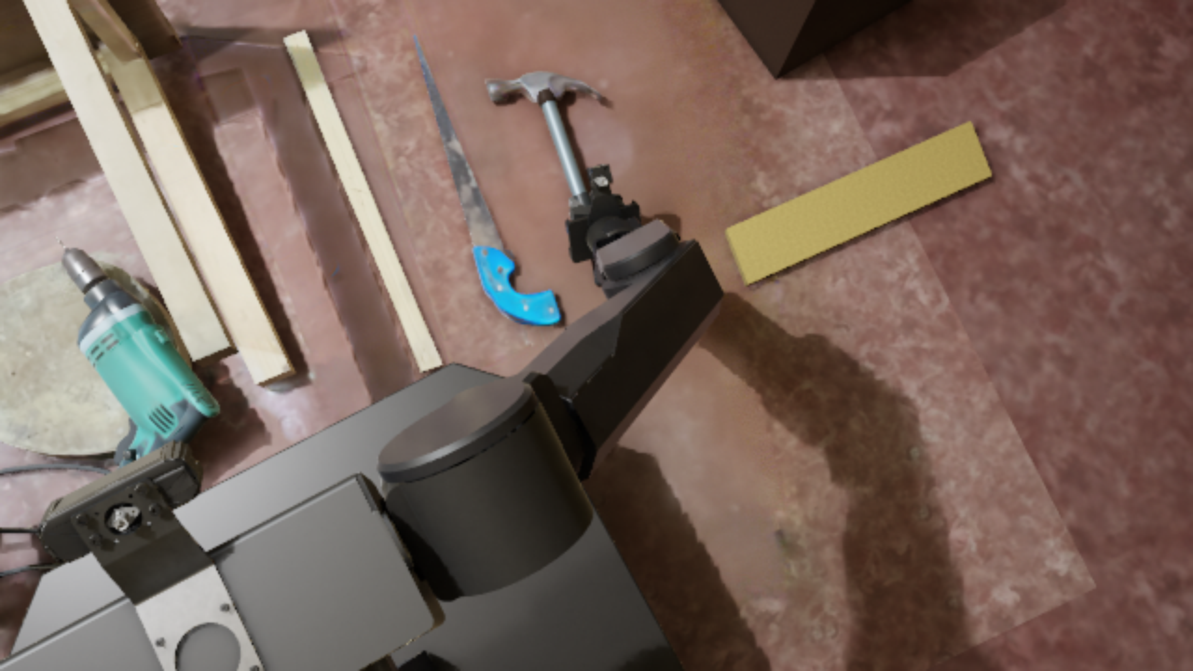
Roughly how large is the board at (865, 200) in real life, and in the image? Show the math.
True size: about 41.5 cm
Opposite edges: (734, 258), (982, 149)
Apparent size = sqrt((982 - 734)^2 + (258 - 149)^2) = 271 px
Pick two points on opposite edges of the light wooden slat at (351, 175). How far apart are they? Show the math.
True size: about 53.8 cm
Opposite edges: (293, 33), (431, 369)
Apparent size = sqrt((431 - 293)^2 + (369 - 33)^2) = 363 px
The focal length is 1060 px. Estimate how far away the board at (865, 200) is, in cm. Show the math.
Depth = focal length * true size / apparent size = 1060 * 41.5 / 271 = 162.3 cm
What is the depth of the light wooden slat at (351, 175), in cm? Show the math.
Depth = focal length * true size / apparent size = 1060 * 53.8 / 363 = 157.1 cm
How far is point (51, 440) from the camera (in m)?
1.33
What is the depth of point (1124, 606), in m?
1.43
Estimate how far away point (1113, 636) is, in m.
1.42
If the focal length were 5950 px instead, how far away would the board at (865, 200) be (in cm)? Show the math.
Depth = focal length * true size / apparent size = 5950 * 41.5 / 271 = 911.2 cm
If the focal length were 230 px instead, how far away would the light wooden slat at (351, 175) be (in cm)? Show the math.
Depth = focal length * true size / apparent size = 230 * 53.8 / 363 = 34.1 cm
